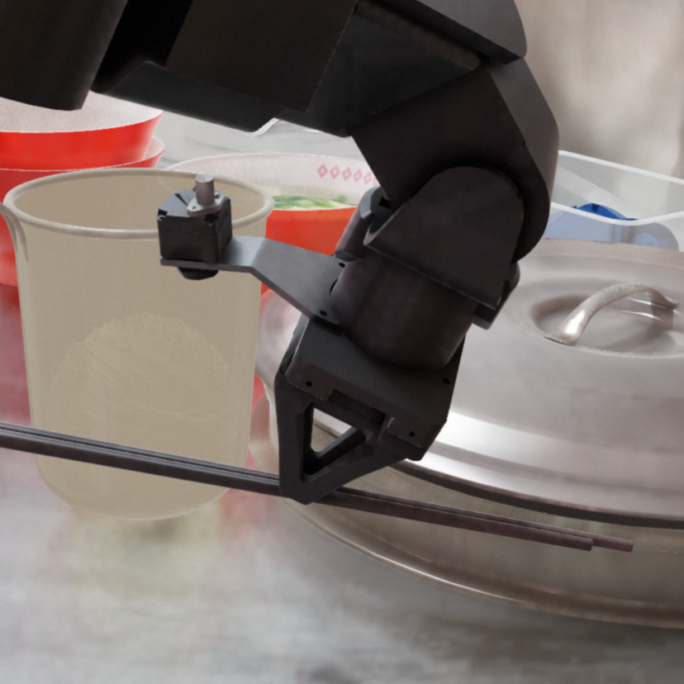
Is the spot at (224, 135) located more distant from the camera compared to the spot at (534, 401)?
yes

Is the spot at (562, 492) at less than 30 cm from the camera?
no

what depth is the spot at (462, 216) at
52.6 cm

